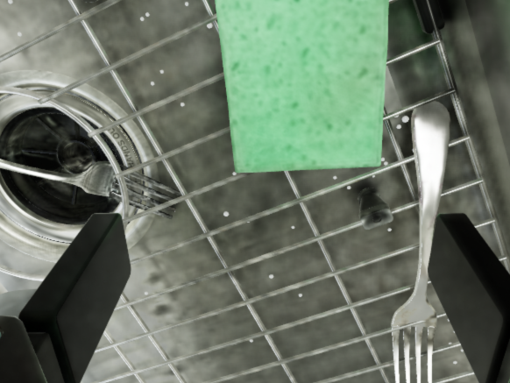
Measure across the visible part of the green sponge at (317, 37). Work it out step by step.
Physical span ≈ 7.6 cm
Opposite edges: (220, 46), (388, 31)
Apparent span = √((388 − 220)² + (46 − 31)²) = 169 px
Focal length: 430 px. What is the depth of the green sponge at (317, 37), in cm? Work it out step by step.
Distance = focal length × physical span ÷ apparent span = 430 × 7.6 ÷ 169 = 19.3 cm
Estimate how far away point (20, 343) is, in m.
0.071
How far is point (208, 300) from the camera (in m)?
0.312
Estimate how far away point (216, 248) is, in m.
0.254
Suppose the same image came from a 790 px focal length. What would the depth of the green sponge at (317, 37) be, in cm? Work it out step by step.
Distance = focal length × physical span ÷ apparent span = 790 × 7.6 ÷ 169 = 35.5 cm
